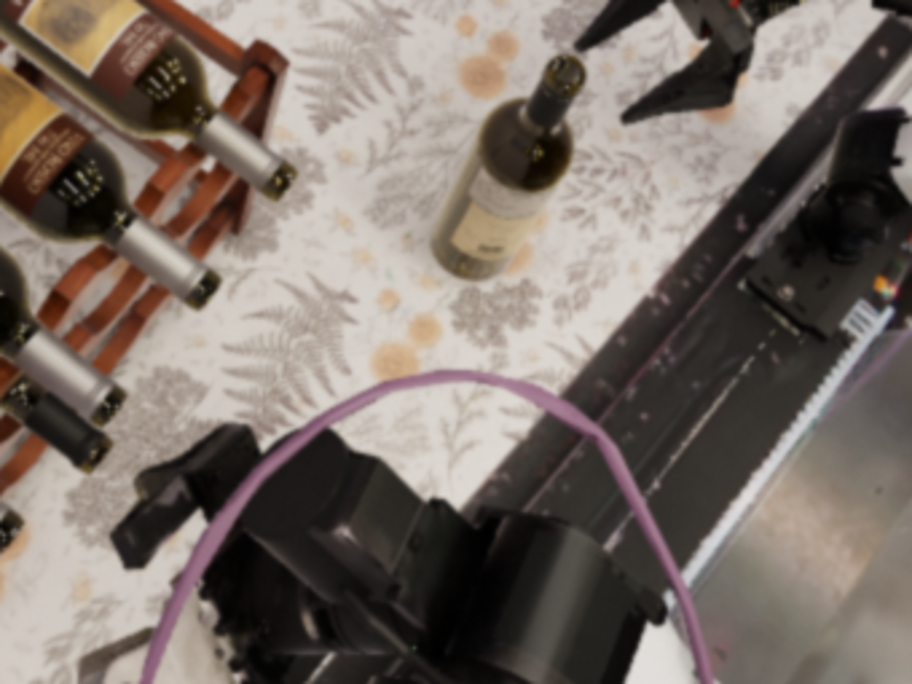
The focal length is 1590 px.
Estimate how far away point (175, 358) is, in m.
1.262
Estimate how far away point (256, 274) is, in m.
1.308
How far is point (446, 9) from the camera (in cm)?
146.6
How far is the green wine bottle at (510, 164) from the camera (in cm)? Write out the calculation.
Physical size ≈ 7.4 cm
Opposite edges: (469, 144), (557, 188)
Apparent size = √((557 − 469)² + (188 − 144)²) = 98 px
Distance = focal length × physical size ÷ apparent size = 1590 × 7.4 ÷ 98 = 120.1 cm
